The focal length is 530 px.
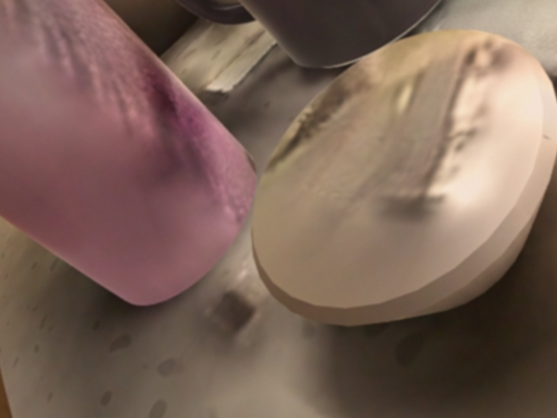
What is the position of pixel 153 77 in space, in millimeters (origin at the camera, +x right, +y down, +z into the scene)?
(-33, -35, 136)

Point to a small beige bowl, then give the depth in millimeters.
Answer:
(387,157), 98 millimeters

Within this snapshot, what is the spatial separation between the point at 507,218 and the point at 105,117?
9.4 cm

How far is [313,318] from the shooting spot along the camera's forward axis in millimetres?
82

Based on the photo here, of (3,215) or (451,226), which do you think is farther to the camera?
(3,215)

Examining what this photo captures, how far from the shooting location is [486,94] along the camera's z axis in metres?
0.084

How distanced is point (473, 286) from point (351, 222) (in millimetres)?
26

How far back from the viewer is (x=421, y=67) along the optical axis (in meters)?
0.100

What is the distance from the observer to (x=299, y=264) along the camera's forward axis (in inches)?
3.57

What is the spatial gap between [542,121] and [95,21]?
0.106 metres

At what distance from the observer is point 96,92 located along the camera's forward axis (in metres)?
0.120

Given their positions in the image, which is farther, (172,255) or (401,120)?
(172,255)

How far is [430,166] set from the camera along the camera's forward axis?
0.088 metres

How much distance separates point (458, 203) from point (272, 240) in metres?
0.036

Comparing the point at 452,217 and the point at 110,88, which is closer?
the point at 452,217

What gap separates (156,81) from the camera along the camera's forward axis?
0.137m

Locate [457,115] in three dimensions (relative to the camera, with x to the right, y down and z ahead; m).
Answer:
(0.031, -0.015, 0.088)

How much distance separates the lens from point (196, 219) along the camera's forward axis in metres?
0.143
